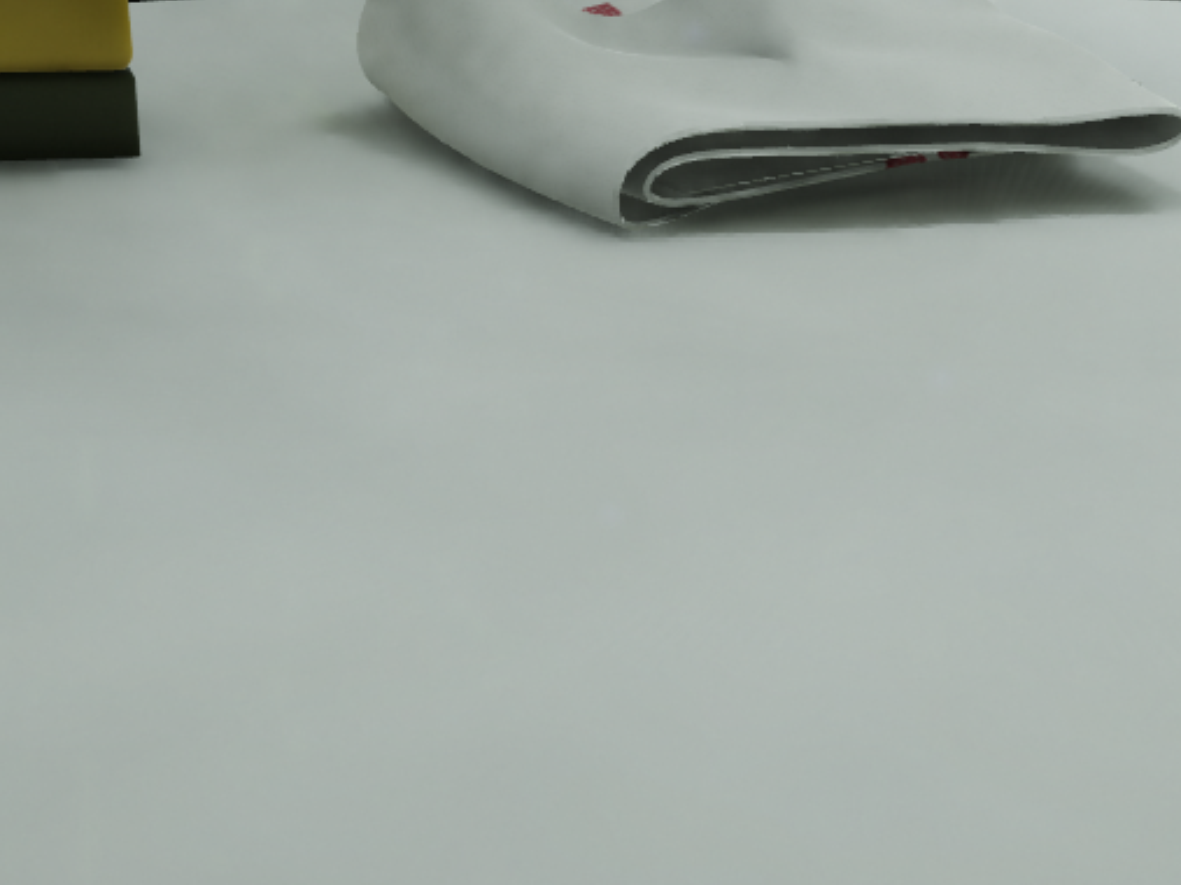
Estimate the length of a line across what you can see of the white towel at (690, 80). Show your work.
Actual size ≈ 19.1 cm
Edges: (375, 87), (1118, 71)
Size in the image = √((1118 − 375)² + (87 − 71)²) = 743 px
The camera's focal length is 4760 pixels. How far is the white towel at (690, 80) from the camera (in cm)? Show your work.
Distance from the camera = focal length × actual size ÷ size in the image = 4760 × 19.1 ÷ 743 = 122.4 cm
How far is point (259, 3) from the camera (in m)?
1.398
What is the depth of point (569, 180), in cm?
113.1
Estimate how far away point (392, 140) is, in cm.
121.4
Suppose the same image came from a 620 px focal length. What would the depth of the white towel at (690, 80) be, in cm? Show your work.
Distance from the camera = focal length × actual size ÷ size in the image = 620 × 19.1 ÷ 743 = 15.9 cm
